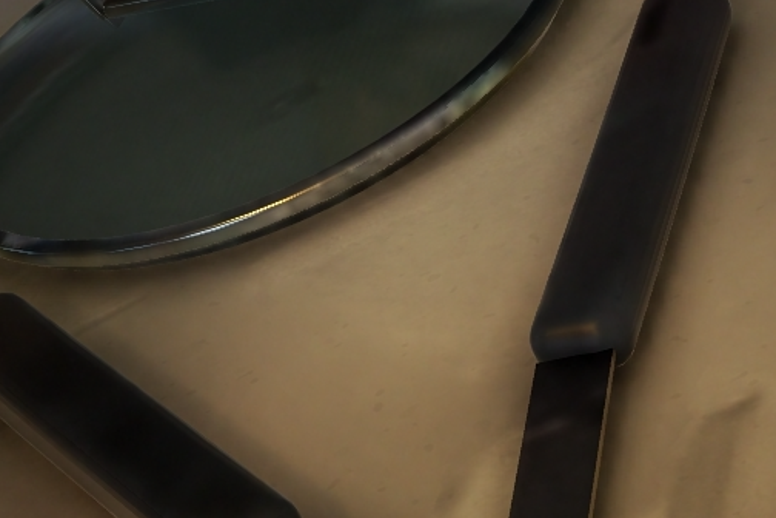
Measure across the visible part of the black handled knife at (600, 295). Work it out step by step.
Physical size ≈ 2.1 cm
Edge pixels: (546, 282), (646, 307)
Size in the image = √((646 − 546)² + (307 − 282)²) = 103 px
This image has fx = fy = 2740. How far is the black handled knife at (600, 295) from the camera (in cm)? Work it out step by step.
Distance from the camera = focal length × physical size ÷ size in the image = 2740 × 2.1 ÷ 103 = 55.9 cm
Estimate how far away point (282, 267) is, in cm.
61.2
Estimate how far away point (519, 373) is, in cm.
54.6
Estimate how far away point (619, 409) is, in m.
0.524
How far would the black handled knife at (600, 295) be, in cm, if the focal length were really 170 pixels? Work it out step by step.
Distance from the camera = focal length × physical size ÷ size in the image = 170 × 2.1 ÷ 103 = 3.5 cm
